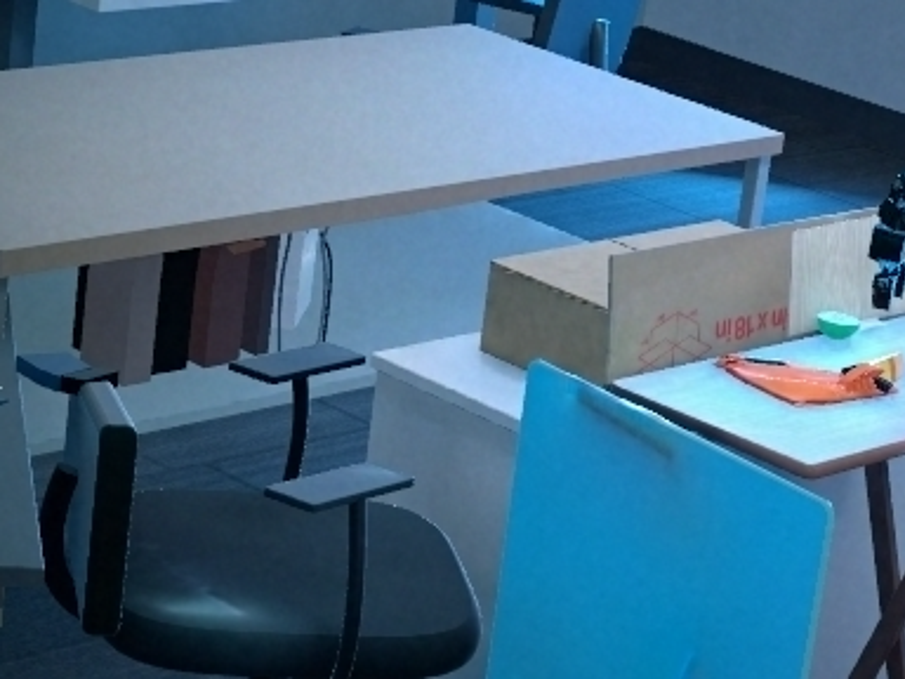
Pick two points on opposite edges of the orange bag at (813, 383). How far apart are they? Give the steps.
Actual size ≈ 21.9 cm
Opposite edges: (740, 379), (899, 389)
Size in pixels = √((899 - 740)² + (389 - 379)²) = 159 px
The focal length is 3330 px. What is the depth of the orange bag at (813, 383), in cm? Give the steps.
Distance from the camera = focal length · actual size / size in pixels = 3330 · 21.9 / 159 = 458.7 cm
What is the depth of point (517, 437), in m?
4.504
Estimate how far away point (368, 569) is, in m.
4.284
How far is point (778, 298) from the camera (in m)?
4.573
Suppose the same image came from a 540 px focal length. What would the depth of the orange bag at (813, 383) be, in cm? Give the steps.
Distance from the camera = focal length · actual size / size in pixels = 540 · 21.9 / 159 = 74.4 cm
